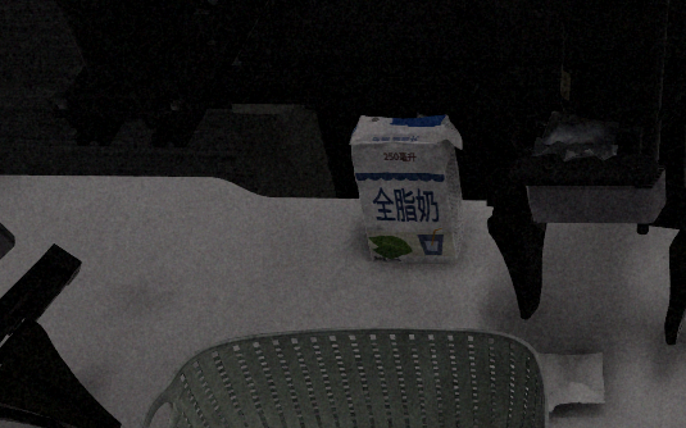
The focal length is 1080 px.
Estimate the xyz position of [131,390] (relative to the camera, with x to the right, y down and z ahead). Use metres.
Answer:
(-0.140, 0.119, 0.744)

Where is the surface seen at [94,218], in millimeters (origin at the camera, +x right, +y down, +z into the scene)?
(-195, 4, 896)

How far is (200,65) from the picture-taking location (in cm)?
99.4

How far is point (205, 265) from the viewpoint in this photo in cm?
82.8

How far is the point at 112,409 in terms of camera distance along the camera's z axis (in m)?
0.73

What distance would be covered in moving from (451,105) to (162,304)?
33.8cm

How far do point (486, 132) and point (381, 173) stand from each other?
0.955 ft

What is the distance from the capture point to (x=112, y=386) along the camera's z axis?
751 mm

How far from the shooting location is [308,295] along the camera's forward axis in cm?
78.3

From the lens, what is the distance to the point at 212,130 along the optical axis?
2306 millimetres

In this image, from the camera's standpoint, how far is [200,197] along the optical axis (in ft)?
2.93

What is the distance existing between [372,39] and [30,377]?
533mm

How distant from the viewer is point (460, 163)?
3.417 ft

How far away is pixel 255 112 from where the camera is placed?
3.402 feet

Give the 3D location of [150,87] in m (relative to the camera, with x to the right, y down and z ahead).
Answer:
(-0.162, -0.107, 0.962)
